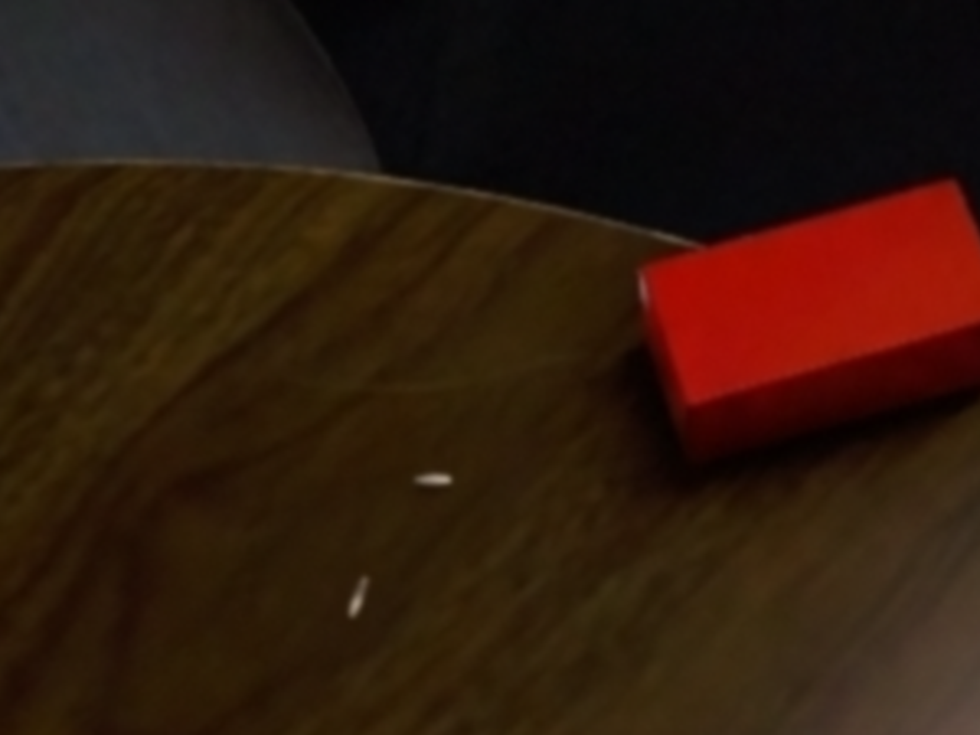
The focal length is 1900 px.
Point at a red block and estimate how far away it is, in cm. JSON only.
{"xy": [821, 354], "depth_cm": 33.0}
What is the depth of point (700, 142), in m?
1.580
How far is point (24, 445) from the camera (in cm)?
37.6
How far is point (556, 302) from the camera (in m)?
0.374
